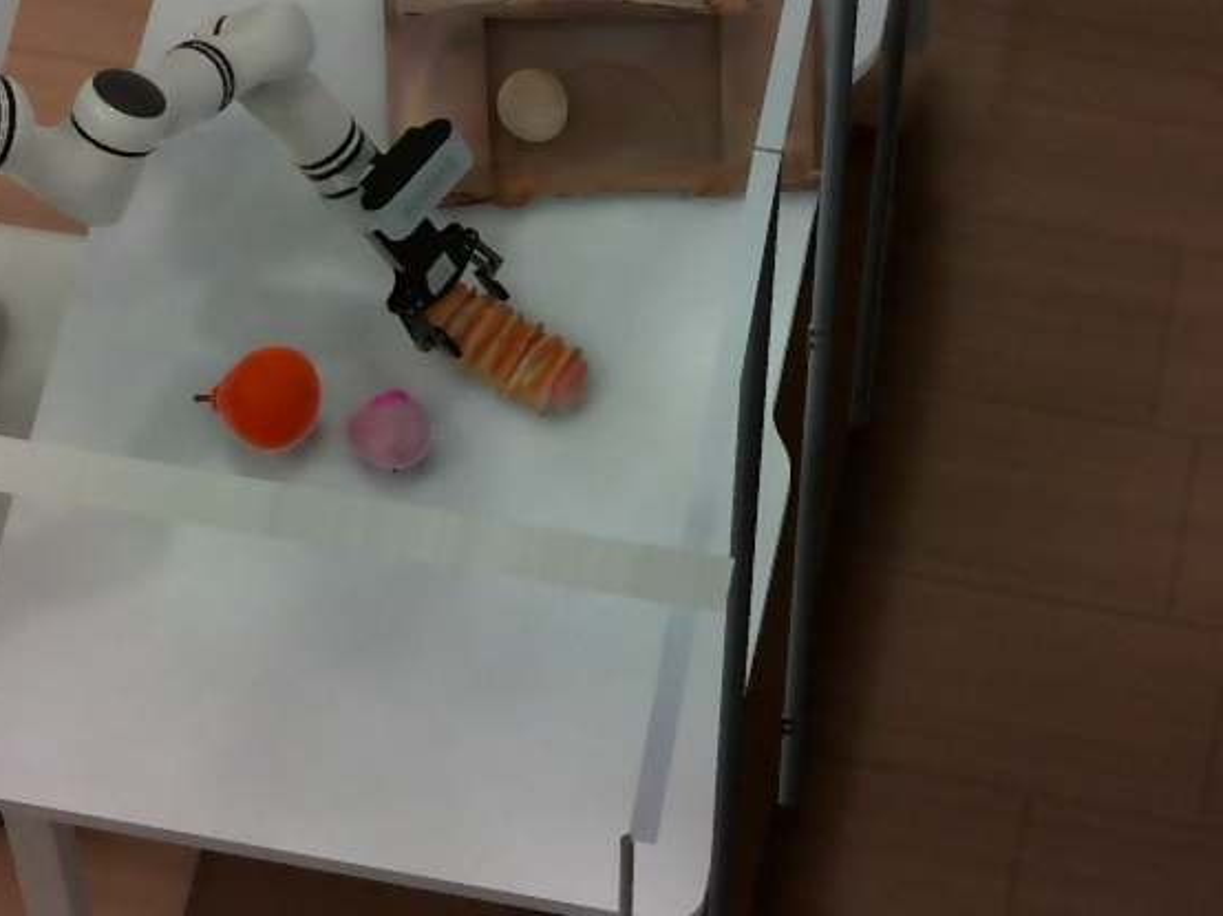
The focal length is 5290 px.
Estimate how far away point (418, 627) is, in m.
4.141
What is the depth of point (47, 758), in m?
4.094
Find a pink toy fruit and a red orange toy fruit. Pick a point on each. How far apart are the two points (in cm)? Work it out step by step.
Pink toy fruit: pixel (385, 424), depth ≈ 416.6 cm
Red orange toy fruit: pixel (290, 402), depth ≈ 415.8 cm
Difference in the image plane ≈ 7.6 cm
Depth difference = 416.6 − 415.8 = 0.8 cm
Straight-line distance = √(difference in the image plane² + depth difference²) = √(7.6² + 0.8²) = 7.6 cm
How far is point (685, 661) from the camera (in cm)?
296.2
